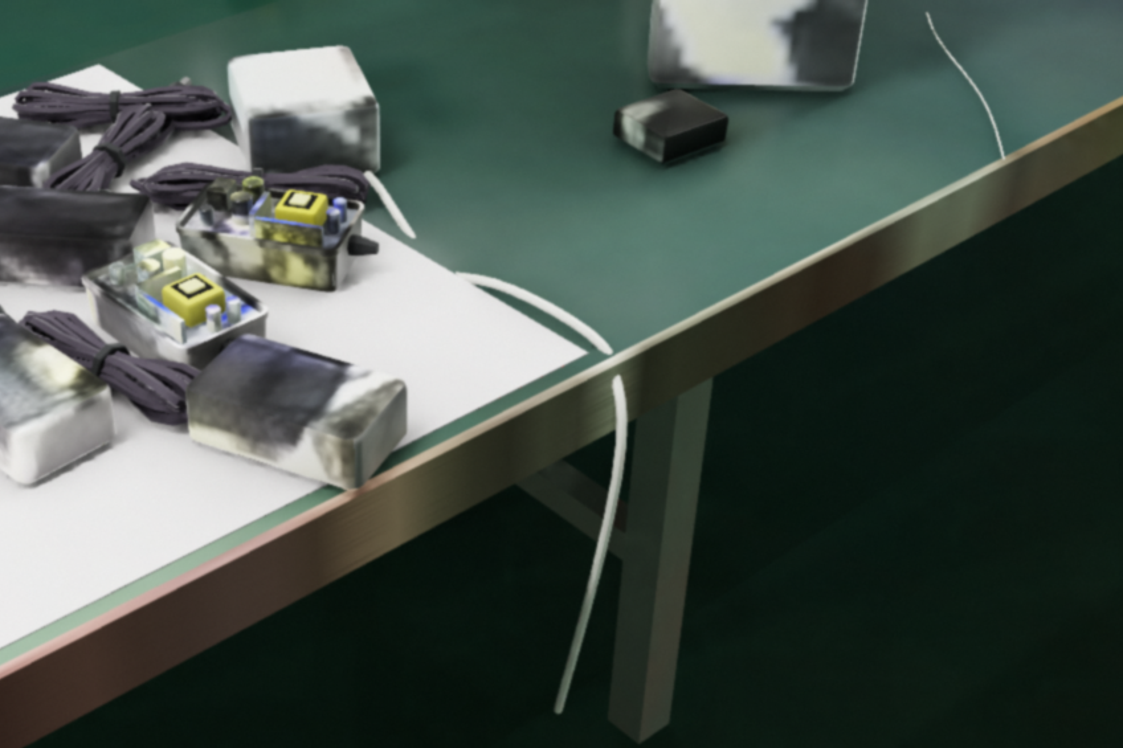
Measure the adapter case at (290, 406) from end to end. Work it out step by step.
True size ≈ 7.4 cm
Edge pixels: (196, 376), (399, 442)
Size in pixels = √((399 - 196)² + (442 - 376)²) = 213 px
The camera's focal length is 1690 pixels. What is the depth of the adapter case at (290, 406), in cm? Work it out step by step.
Distance from the camera = focal length × true size / size in pixels = 1690 × 7.4 / 213 = 58.7 cm
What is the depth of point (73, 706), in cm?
53.2
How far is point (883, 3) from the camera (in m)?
0.915
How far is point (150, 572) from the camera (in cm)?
54.2
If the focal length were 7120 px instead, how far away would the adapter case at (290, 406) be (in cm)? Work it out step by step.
Distance from the camera = focal length × true size / size in pixels = 7120 × 7.4 / 213 = 247.4 cm
